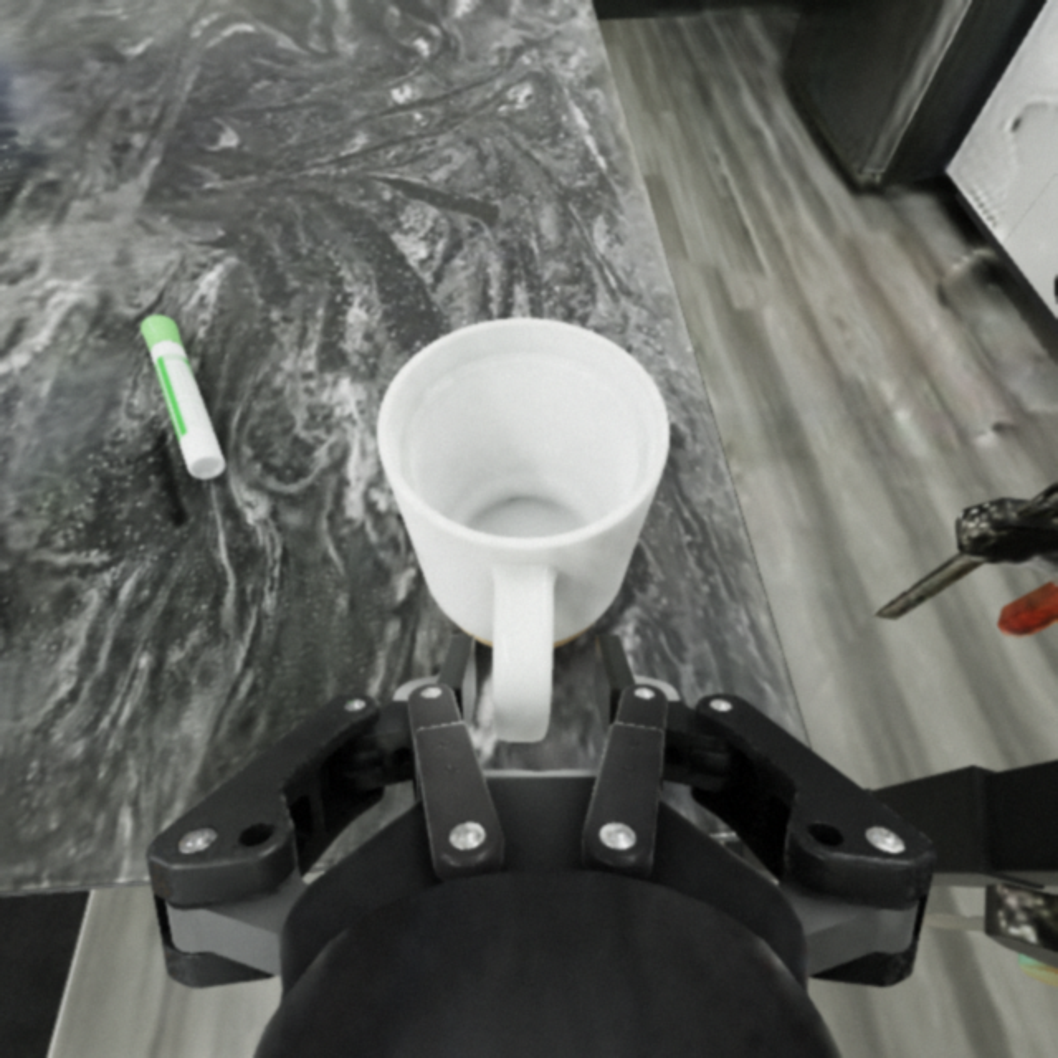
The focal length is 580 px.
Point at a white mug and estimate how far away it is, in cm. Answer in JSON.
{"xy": [485, 509], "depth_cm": 27.2}
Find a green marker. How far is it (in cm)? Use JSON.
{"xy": [185, 389], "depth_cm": 31.2}
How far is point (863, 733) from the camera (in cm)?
117.2
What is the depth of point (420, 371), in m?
0.19
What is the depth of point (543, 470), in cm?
25.9
